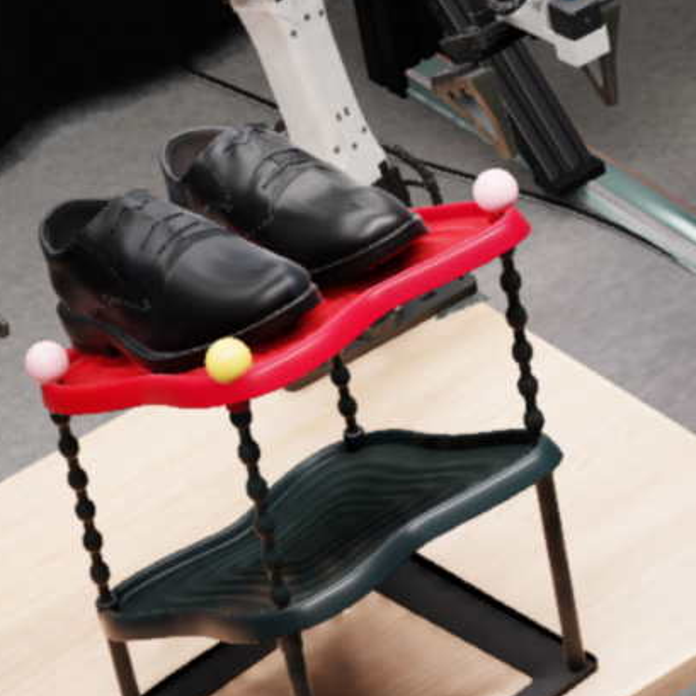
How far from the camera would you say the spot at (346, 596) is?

3.02 m

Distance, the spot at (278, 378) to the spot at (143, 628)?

0.35 m

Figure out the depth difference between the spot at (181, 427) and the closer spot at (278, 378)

0.71 m

